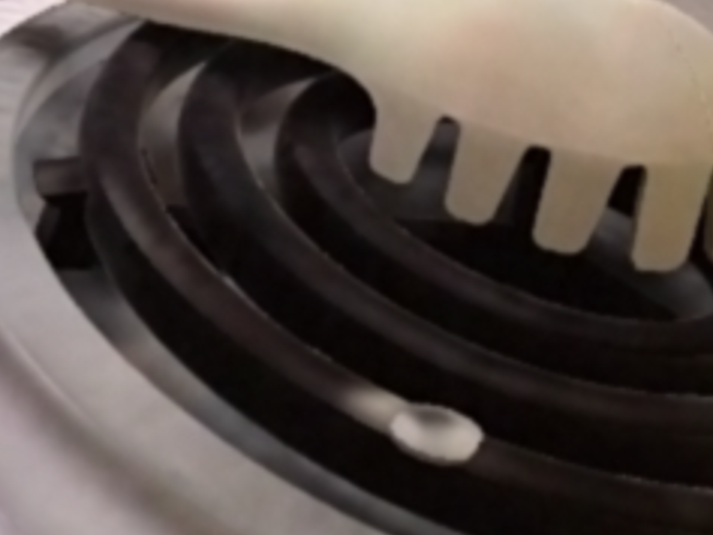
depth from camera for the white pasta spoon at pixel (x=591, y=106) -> ~13 cm.
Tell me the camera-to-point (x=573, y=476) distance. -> ~11 cm.
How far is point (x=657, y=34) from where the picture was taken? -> ~14 cm.
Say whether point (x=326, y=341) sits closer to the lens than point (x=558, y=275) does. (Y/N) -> Y.
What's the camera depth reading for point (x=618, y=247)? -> ~17 cm.
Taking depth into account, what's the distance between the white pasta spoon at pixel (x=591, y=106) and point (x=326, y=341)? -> ~3 cm.
